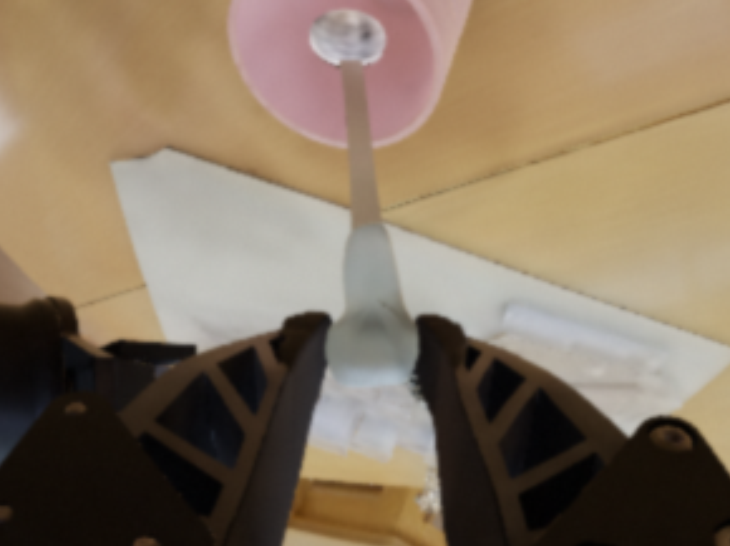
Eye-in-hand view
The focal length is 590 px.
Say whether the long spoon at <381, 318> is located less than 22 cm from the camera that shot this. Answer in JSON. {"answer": true}
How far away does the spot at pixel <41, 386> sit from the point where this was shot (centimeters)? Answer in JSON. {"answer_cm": 16.9}
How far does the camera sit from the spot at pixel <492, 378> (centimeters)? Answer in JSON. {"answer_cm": 9.7}
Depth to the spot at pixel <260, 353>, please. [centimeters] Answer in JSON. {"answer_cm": 9.4}
